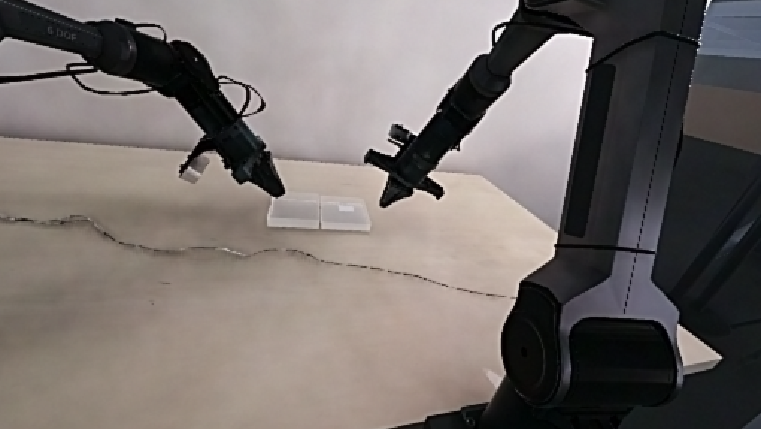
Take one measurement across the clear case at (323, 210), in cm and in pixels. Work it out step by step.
Physical size ≈ 19.3 cm
Edge pixels: (268, 208), (368, 213)
Size in the image = √((368 − 268)² + (213 − 208)²) = 100 px
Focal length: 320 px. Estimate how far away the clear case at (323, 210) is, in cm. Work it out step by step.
Depth = focal length × physical size / size in the image = 320 × 19.3 / 100 = 61.8 cm
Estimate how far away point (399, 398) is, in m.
0.324
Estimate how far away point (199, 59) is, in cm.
44.3
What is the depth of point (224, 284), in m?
0.415
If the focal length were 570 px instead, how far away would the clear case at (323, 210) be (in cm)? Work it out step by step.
Depth = focal length × physical size / size in the image = 570 × 19.3 / 100 = 110.0 cm
